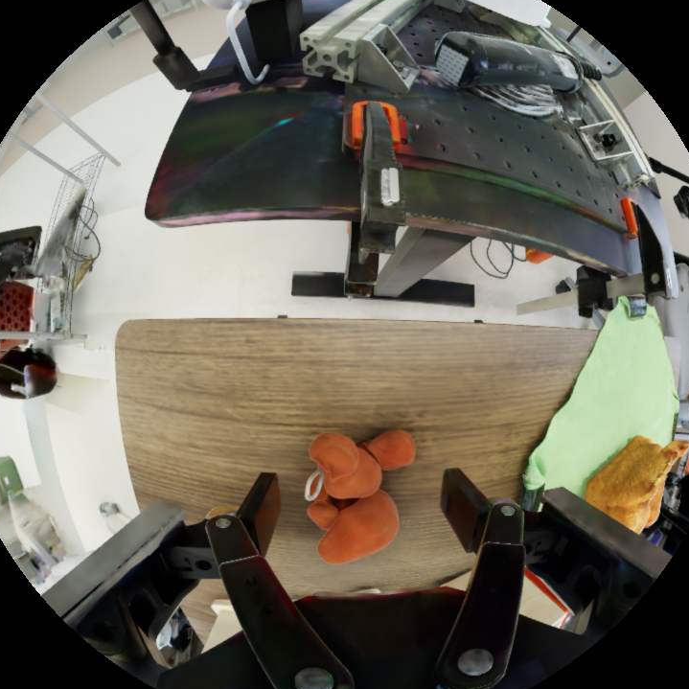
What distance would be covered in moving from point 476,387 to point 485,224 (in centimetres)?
10.3

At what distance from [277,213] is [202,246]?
2.919 feet

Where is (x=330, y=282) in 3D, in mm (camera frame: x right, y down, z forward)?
(-45, -195, 835)

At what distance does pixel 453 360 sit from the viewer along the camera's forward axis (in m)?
0.151

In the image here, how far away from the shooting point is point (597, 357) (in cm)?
15.4

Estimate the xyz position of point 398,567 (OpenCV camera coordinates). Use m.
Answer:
(0.040, 0.166, 0.152)

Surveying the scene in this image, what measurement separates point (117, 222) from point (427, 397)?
1399 mm

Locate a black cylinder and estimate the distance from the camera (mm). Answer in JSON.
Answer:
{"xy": [454, 65], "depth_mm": 111}

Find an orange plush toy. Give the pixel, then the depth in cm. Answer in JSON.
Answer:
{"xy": [347, 496], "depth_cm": 11.8}

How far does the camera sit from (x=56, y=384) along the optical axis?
32.13 inches

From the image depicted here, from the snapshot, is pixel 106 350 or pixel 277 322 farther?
pixel 106 350

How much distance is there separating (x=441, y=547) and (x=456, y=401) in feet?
0.378

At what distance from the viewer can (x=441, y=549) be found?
15.3 cm

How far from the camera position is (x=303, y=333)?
0.487 feet

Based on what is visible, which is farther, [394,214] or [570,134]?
[570,134]

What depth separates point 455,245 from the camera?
361 mm

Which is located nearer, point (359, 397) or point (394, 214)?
point (394, 214)

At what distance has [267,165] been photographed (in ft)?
0.467

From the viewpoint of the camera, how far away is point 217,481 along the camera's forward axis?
148mm
